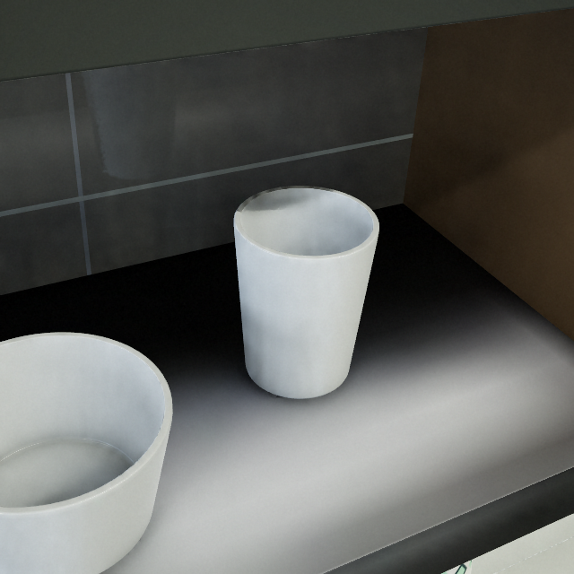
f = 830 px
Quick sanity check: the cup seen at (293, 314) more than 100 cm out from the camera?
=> no
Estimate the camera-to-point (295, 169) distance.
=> I'd estimate 65.8 cm.
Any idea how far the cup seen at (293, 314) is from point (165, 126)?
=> 19.2 cm
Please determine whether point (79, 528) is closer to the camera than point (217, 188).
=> yes
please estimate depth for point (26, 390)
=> 45.5 cm or so.
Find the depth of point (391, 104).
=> Roughly 66.9 cm from the viewpoint.
